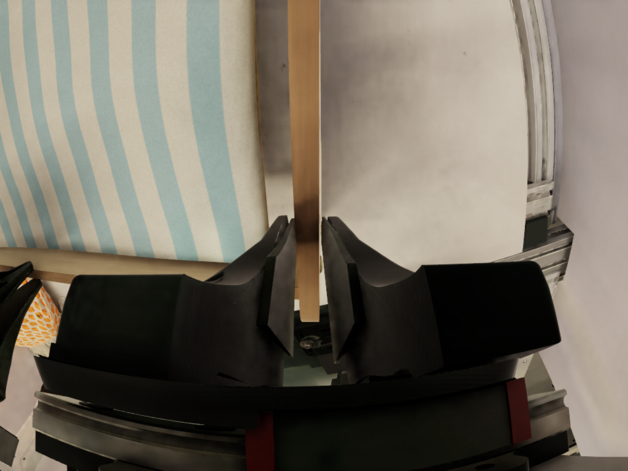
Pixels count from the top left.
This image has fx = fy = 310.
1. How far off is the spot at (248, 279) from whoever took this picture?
2.7 inches
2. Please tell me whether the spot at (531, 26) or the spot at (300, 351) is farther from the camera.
The spot at (300, 351)
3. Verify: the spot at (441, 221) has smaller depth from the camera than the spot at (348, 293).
Nope
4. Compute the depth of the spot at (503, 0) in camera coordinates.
7.4 inches
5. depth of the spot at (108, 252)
8.9 inches
